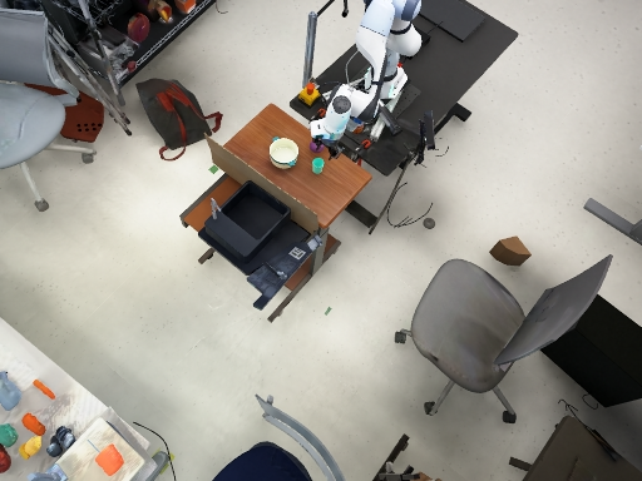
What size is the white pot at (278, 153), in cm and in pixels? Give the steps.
Real size ≈ 12.4 cm
Edges: (269, 150), (297, 156)
Apparent size = √((297 − 269)² + (156 − 150)²) = 29 px
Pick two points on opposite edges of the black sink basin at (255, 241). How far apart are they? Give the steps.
Real size ≈ 46.7 cm
Edges: (211, 199), (291, 276)
Apparent size = √((291 − 211)² + (276 − 199)²) = 111 px
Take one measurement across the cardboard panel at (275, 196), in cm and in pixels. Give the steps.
Real size ≈ 60.3 cm
Edges: (209, 149), (318, 227)
Apparent size = √((318 − 209)² + (227 − 149)²) = 134 px
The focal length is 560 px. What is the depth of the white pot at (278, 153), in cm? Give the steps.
Distance = focal length × real size ÷ apparent size = 560 × 12.4 ÷ 29 = 239.4 cm
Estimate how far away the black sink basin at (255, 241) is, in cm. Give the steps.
Distance = focal length × real size ÷ apparent size = 560 × 46.7 ÷ 111 = 235.6 cm
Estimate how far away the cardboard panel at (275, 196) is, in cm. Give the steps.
Distance = focal length × real size ÷ apparent size = 560 × 60.3 ÷ 134 = 252.0 cm
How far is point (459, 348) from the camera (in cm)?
245.6
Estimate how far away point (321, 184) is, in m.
2.453
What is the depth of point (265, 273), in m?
2.350
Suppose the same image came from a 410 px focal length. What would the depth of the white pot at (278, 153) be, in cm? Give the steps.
Distance = focal length × real size ÷ apparent size = 410 × 12.4 ÷ 29 = 175.3 cm
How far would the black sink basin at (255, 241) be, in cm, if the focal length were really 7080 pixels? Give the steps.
Distance = focal length × real size ÷ apparent size = 7080 × 46.7 ÷ 111 = 2978.7 cm
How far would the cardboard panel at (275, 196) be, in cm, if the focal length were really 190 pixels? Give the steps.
Distance = focal length × real size ÷ apparent size = 190 × 60.3 ÷ 134 = 85.5 cm
